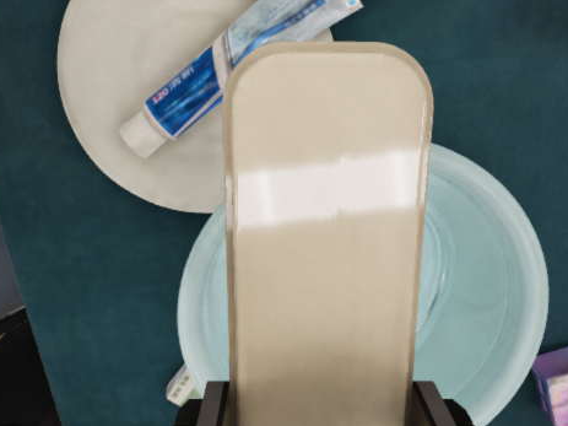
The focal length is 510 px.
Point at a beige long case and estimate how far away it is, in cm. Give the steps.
Location: (326, 284)
Endpoints: (225, 241), (423, 241)
Size in the image = 423 − 225 = 198 px
Physical size ≈ 5.2 cm
Distance from the camera = focal length × physical size ÷ size in the image = 510 × 5.2 ÷ 198 = 13.4 cm
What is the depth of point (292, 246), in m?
0.130
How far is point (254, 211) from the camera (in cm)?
12.7
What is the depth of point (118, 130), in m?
0.399
